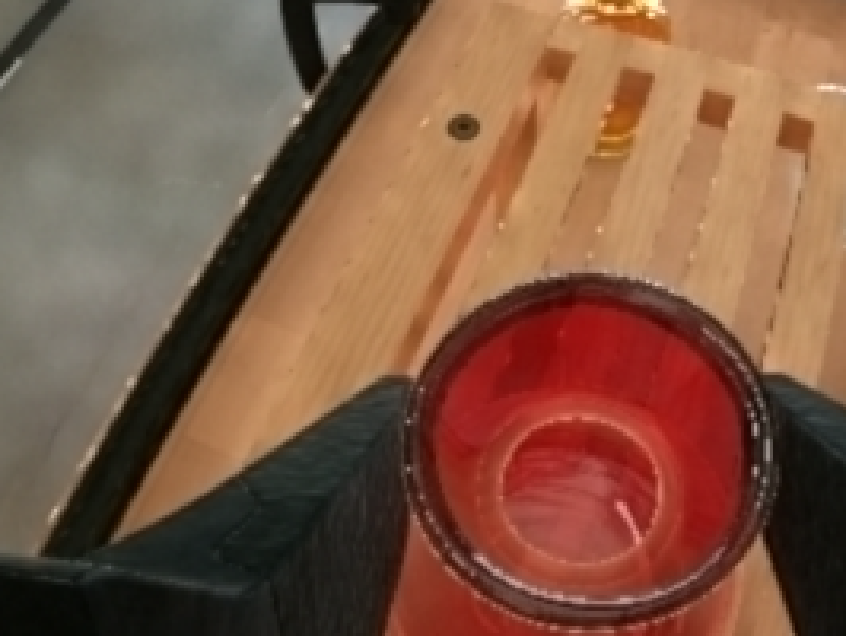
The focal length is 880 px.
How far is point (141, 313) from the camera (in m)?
1.280
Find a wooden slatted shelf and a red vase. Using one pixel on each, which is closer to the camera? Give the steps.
Wooden slatted shelf: pixel (402, 262), depth ~ 23.4 cm
Red vase: pixel (545, 456), depth ~ 19.1 cm
Compare the depths: 19.1 < 23.4
Closer to the camera: red vase
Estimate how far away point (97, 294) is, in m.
1.302
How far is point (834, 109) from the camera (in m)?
0.256
